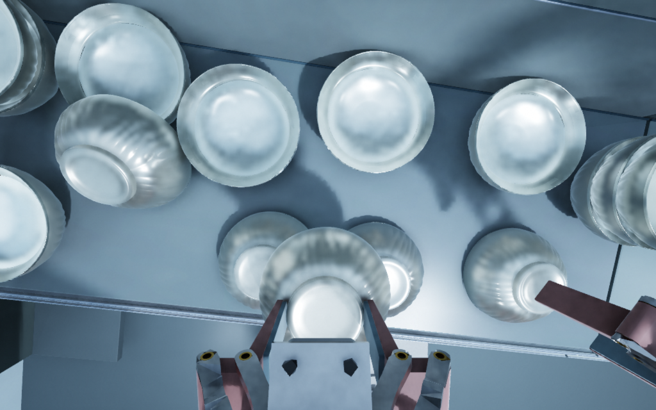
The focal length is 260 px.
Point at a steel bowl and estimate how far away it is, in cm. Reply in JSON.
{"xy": [216, 128], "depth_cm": 27.3}
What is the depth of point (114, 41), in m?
0.257
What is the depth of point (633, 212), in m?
0.235
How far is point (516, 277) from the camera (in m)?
0.281
